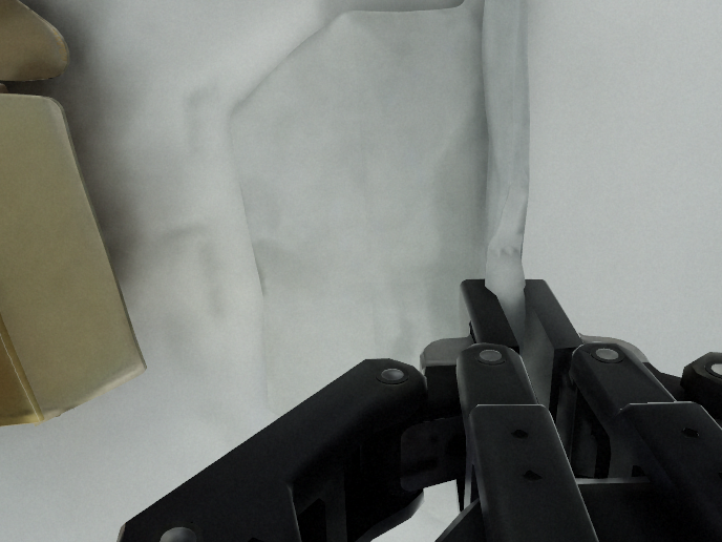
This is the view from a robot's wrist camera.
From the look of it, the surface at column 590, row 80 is 9.8in from the camera.
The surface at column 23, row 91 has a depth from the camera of 9.9in.
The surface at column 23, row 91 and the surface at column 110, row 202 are 1.9in apart.
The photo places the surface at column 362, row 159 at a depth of 10.0in.
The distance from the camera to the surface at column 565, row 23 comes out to 9.5in.
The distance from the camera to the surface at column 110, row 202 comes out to 10.5in.
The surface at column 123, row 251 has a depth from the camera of 10.8in.
